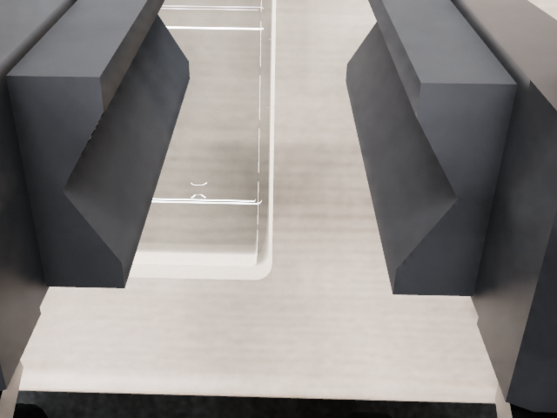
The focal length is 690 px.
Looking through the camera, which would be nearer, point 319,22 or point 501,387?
point 501,387

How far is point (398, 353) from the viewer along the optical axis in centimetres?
14.8

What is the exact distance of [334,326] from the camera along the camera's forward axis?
0.147 meters

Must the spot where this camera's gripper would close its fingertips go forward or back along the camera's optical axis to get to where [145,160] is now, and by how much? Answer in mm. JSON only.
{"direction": "back", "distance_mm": 27}

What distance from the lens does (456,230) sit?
62mm

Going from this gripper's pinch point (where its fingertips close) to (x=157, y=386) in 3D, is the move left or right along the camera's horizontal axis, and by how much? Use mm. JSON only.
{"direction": "left", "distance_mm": 24}

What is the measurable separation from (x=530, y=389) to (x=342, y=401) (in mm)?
745

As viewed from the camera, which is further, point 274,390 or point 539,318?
point 274,390

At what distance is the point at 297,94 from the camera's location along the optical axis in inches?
5.85

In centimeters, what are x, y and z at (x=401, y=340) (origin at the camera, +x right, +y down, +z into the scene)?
(2.6, 2.8, 14.8)

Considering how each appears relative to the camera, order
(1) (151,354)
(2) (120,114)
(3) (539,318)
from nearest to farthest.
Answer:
(3) (539,318) < (2) (120,114) < (1) (151,354)

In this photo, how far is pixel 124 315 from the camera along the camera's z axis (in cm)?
14.7

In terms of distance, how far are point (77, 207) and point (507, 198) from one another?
1.44 inches

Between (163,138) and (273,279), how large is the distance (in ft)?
0.219

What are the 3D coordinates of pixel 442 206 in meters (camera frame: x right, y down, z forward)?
(0.015, 0.000, 0.062)

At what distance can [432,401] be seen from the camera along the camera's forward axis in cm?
14.7

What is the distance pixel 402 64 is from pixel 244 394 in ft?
0.329

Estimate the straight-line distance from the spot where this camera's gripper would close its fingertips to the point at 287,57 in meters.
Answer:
0.043

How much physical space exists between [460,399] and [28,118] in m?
0.118

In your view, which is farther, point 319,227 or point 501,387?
point 319,227

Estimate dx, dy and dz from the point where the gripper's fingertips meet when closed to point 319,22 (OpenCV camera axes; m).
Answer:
(0.010, -0.011, 0.043)

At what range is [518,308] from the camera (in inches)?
2.12

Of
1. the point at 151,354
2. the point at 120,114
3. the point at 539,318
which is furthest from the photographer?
the point at 151,354

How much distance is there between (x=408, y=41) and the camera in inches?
2.51

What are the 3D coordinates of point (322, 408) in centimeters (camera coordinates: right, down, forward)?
(4.9, 22.1, 77.1)

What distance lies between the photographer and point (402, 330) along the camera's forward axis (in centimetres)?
14.8
